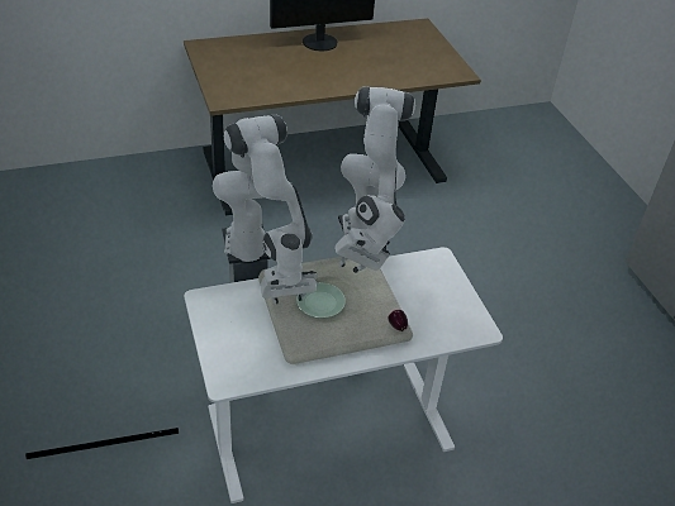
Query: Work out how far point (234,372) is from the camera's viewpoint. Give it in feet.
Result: 9.2
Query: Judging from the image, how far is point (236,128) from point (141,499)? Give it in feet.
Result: 5.1
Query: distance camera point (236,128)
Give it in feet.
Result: 8.9
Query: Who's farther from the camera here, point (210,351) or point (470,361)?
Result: point (470,361)
